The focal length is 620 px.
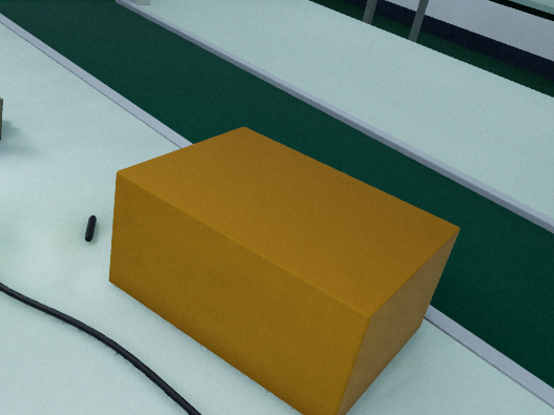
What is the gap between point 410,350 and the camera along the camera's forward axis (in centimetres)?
53.7

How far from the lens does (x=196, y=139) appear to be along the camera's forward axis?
33.08 inches

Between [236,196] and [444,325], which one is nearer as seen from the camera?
[236,196]

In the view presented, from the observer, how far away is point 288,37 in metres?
1.382

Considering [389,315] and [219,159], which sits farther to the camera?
[219,159]

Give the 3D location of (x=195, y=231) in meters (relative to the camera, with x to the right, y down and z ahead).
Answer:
(-0.060, 0.018, 0.451)

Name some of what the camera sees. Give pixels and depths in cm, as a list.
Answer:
- orange carton (358, 290): 40.7 cm

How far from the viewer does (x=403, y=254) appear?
45.8 centimetres

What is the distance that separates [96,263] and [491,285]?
0.410 meters

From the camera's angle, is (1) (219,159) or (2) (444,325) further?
(2) (444,325)

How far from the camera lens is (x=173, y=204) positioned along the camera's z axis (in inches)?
17.98

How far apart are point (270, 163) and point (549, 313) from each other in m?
0.336

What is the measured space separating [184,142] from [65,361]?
0.405 meters

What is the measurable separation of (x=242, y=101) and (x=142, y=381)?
628 millimetres

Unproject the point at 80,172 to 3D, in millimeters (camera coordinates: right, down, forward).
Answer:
(-221, -39, 690)

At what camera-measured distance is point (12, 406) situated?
407 mm

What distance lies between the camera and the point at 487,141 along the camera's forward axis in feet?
3.415

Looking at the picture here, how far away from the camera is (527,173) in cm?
94.9
